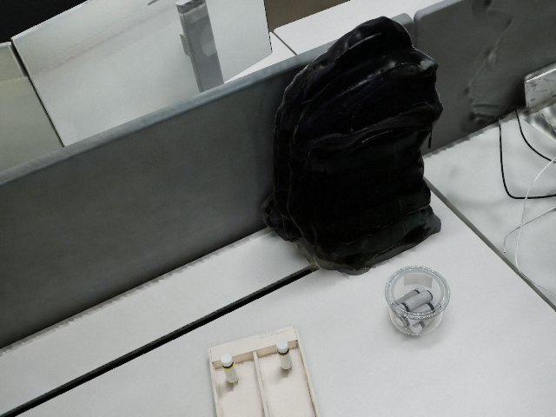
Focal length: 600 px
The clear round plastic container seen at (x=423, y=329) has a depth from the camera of 1.2 m.
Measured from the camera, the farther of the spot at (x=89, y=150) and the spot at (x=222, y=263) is the spot at (x=222, y=263).
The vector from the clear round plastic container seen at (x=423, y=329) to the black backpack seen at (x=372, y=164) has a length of 0.3 m.
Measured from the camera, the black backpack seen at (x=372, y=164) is 1.2 m away.
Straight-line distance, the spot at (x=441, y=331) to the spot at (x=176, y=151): 0.6 m.
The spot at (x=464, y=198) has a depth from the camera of 1.4 m.
